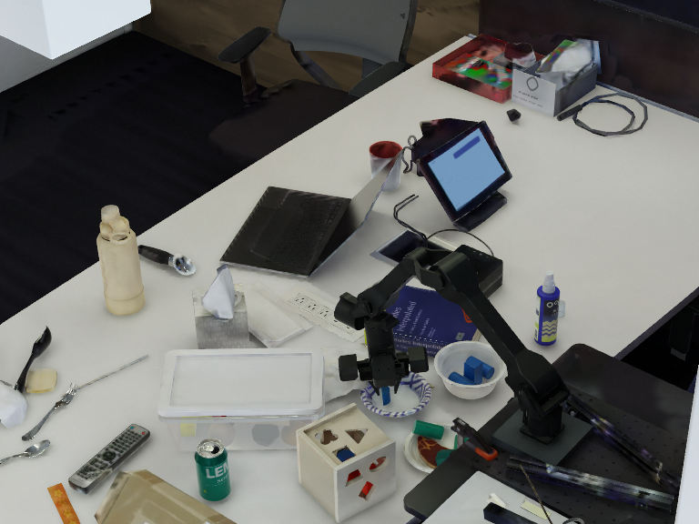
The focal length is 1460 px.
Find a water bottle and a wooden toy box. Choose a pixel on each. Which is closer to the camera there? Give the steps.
Water bottle: pixel (111, 243), depth ≈ 327.9 cm
Wooden toy box: pixel (324, 459), depth ≈ 278.8 cm
Comparison: 278.8 < 327.9
Answer: wooden toy box
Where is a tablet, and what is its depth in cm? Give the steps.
Pixel: (462, 176)
Edge pixels: (450, 141), (494, 213)
Size in pixels = √((494 − 450)² + (213 − 141)²) = 84 px
Actual size ≈ 21.8 cm
Distance = focal length × actual size / size in pixels = 1460 × 21.8 / 84 = 378.9 cm
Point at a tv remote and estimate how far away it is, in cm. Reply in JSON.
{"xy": [96, 468], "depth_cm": 294.7}
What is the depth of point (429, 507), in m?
2.67
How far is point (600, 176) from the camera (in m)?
3.82
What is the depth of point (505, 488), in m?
2.69
